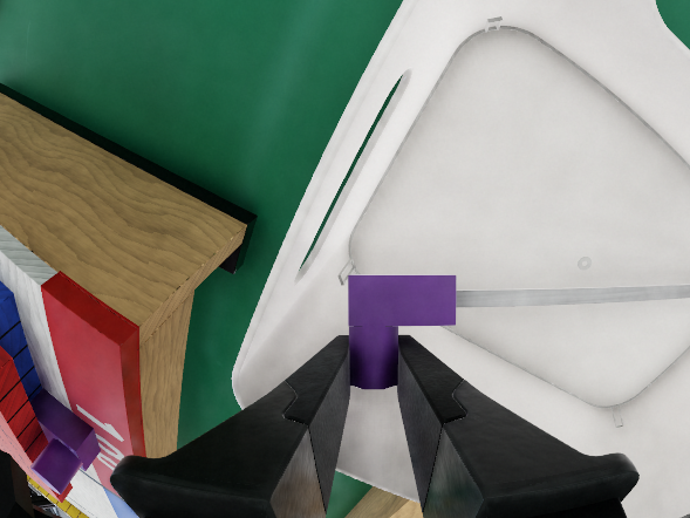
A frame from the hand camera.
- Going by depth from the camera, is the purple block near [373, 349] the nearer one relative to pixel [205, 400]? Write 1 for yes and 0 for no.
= 1
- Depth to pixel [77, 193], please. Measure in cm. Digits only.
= 12.7
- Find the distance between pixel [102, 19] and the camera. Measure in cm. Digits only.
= 13.8
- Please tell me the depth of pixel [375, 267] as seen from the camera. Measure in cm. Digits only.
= 16.1
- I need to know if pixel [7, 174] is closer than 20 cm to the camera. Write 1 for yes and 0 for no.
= 1
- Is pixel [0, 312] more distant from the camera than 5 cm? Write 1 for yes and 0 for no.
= 1
